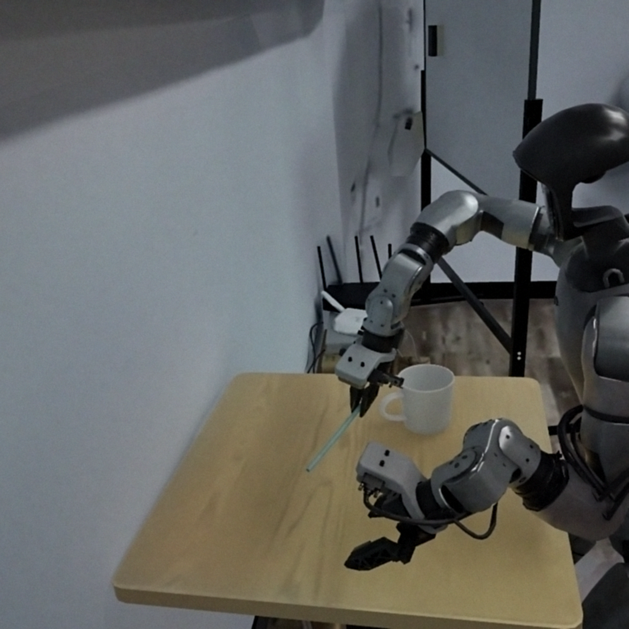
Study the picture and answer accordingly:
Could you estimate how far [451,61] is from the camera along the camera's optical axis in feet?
8.235

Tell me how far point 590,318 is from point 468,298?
181.6cm

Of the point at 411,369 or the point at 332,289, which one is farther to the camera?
the point at 332,289

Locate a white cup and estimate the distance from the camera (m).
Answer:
(427, 399), 1.148 m

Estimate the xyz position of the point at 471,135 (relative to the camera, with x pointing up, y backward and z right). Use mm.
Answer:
(613, -2373, 538)

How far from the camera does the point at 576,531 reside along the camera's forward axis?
767mm

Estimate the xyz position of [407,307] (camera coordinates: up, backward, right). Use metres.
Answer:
(0.010, -1.018, 0.137)

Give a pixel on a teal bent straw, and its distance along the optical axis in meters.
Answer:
[307, 468], 0.977 meters

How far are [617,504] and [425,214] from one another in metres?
0.477

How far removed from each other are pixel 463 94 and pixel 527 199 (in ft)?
2.120

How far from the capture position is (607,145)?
75.1 cm

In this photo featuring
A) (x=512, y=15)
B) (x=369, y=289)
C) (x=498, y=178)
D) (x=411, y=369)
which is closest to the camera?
(x=411, y=369)

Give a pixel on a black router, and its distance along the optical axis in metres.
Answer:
(354, 296), 2.566 metres

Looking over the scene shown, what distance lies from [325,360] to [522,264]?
2.349 ft

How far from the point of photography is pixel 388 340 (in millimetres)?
1020

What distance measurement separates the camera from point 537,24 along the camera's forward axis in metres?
1.772

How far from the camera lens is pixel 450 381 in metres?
1.197

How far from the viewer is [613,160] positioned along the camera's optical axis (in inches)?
29.74

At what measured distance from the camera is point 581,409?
80.6cm

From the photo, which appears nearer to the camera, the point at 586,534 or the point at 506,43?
the point at 586,534
